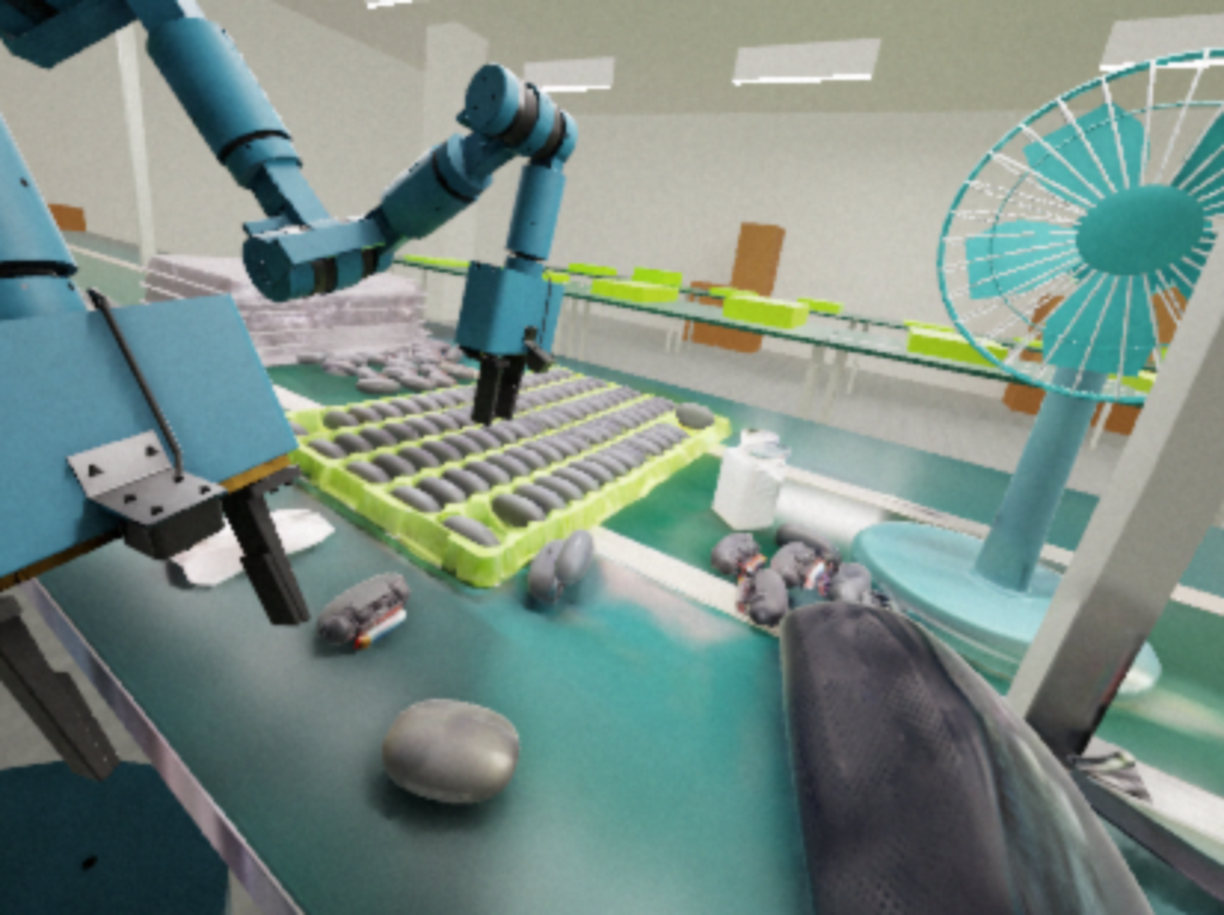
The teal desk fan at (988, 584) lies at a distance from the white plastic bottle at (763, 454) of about 239 mm.
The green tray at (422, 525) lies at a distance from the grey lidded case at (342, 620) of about 115 mm.
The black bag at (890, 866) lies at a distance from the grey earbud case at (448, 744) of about 197 mm.
